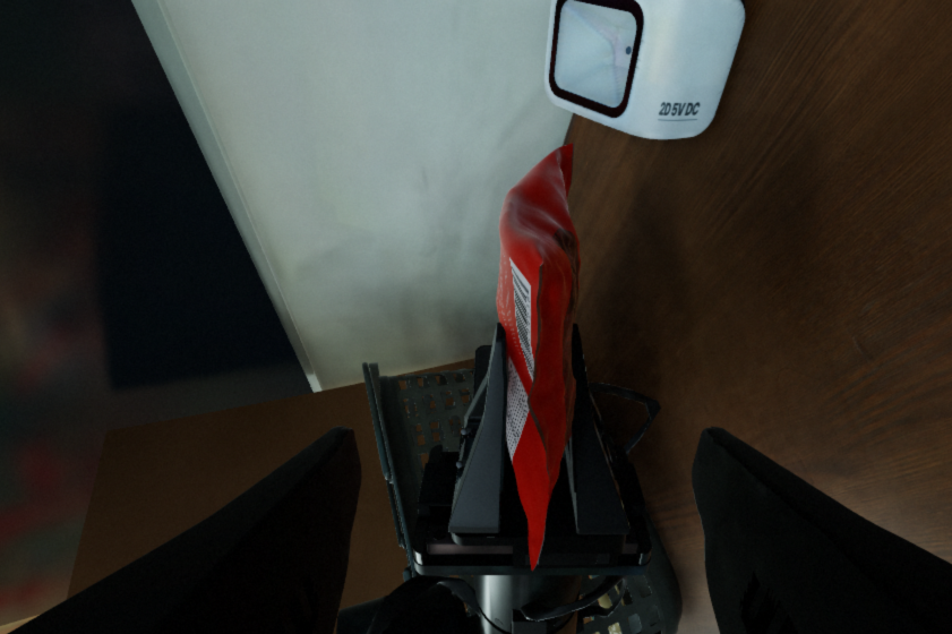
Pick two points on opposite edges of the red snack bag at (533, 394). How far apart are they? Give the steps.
Physical size ≈ 15.1 cm
Opposite edges: (528, 553), (542, 158)
Size in pixels = √((542 − 528)² + (553 − 158)²) = 395 px
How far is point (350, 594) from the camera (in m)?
0.788
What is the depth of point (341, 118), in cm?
46.5
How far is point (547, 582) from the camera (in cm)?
21.7
